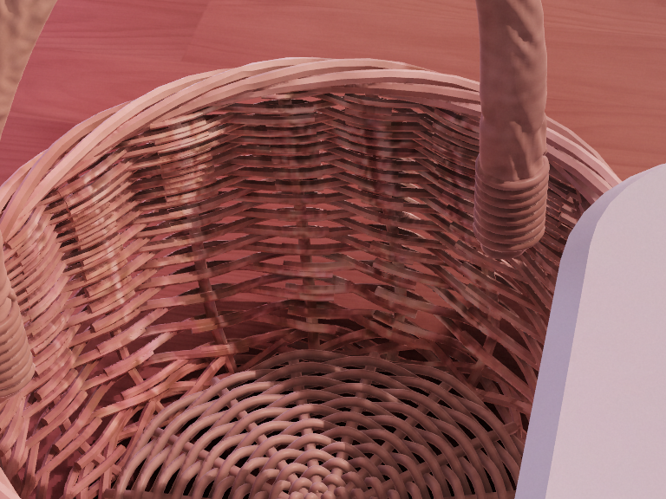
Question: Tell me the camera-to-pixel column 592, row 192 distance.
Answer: Approximately 17.3in.

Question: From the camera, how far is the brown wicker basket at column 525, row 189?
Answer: Approximately 15.9in.

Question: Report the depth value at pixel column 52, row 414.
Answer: Approximately 20.1in.

